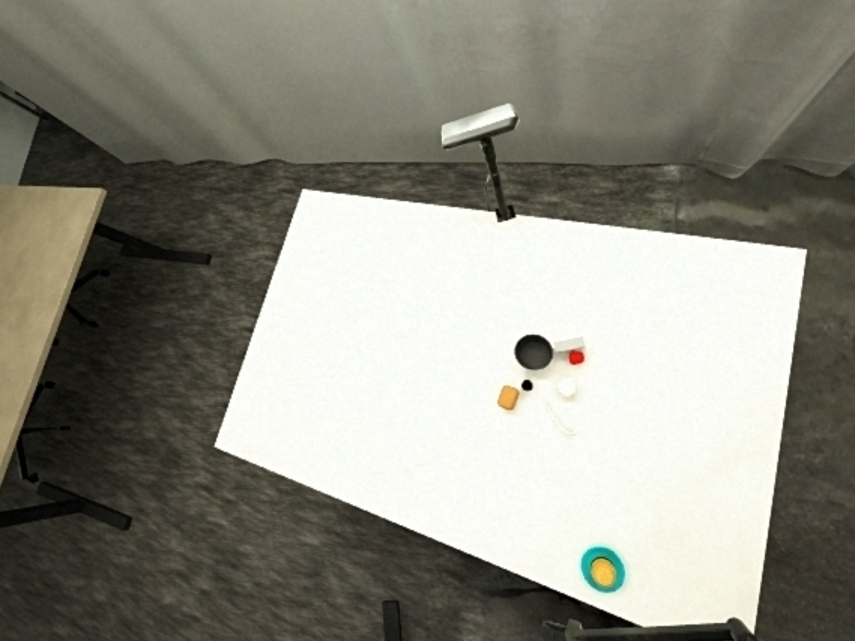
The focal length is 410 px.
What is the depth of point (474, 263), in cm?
123.5
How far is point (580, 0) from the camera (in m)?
1.26
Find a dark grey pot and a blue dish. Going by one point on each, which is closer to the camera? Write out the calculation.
Dark grey pot: pixel (528, 350), depth ≈ 112.5 cm
Blue dish: pixel (589, 578), depth ≈ 96.1 cm
Compare the depths: 96.1 < 112.5
Closer to the camera: blue dish
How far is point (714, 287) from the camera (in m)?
1.03
